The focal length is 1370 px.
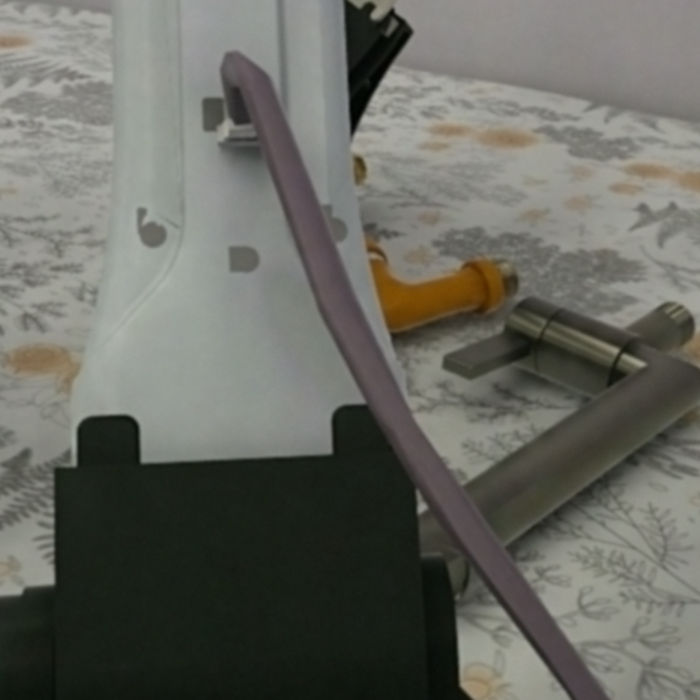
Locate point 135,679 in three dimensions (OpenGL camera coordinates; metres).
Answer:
(-0.037, -0.057, -0.242)

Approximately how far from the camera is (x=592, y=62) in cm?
100.3

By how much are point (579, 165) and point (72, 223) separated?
328mm

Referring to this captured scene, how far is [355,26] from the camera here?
687 mm

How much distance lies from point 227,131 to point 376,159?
645 mm

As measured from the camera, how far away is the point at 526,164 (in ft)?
2.912

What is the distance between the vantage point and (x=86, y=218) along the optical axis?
79.5 cm

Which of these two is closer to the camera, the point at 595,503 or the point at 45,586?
the point at 45,586

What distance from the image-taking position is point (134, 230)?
0.852ft

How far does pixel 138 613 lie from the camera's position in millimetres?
243

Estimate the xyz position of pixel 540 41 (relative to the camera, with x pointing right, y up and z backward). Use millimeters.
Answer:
(144, 234, -1019)

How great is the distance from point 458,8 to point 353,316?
2.953 ft

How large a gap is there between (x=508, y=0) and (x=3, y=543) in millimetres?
659

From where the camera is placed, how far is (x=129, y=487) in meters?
0.247

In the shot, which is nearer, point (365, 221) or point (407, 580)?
point (407, 580)

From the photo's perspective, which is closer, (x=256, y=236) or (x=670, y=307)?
(x=256, y=236)

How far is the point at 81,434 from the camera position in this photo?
0.819 feet
